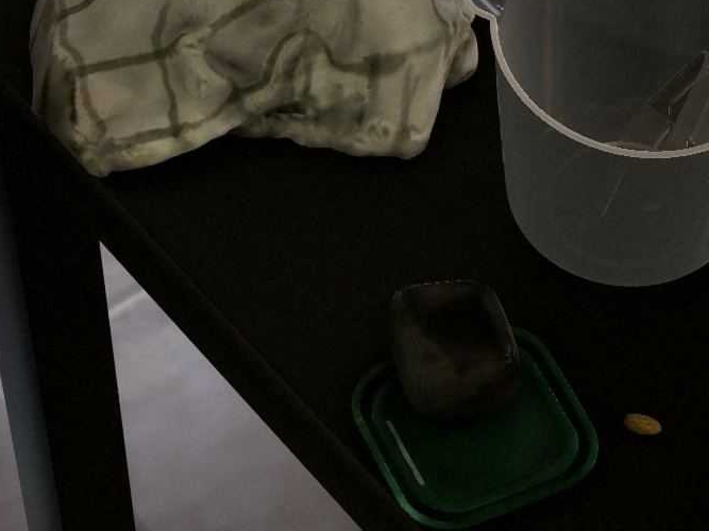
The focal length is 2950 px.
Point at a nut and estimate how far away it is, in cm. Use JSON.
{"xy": [634, 422], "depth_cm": 125.8}
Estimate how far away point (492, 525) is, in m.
1.234
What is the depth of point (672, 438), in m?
1.258
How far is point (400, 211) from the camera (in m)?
1.336
